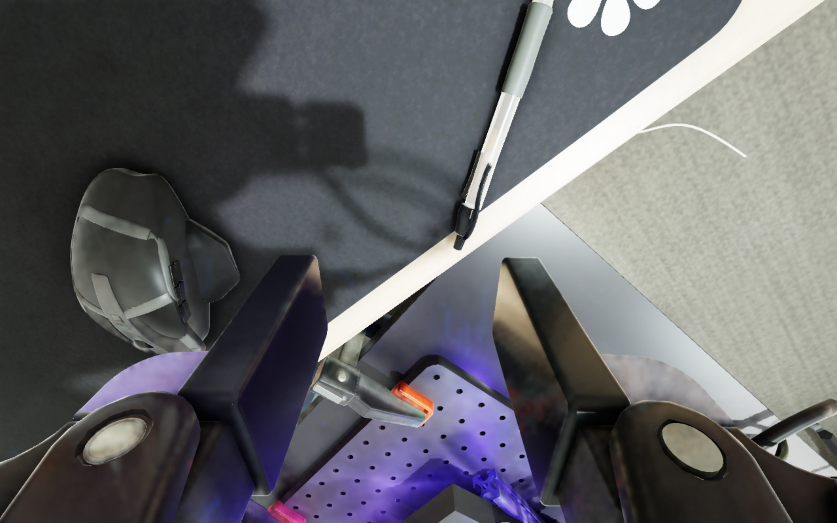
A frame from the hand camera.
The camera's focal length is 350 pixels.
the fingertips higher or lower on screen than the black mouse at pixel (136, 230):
lower
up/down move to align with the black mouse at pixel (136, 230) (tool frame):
down: 29 millimetres
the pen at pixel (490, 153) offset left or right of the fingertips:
right: 39 millimetres
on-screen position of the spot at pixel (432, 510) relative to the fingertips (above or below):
below
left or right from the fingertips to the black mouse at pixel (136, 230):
left
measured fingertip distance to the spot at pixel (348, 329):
184 millimetres
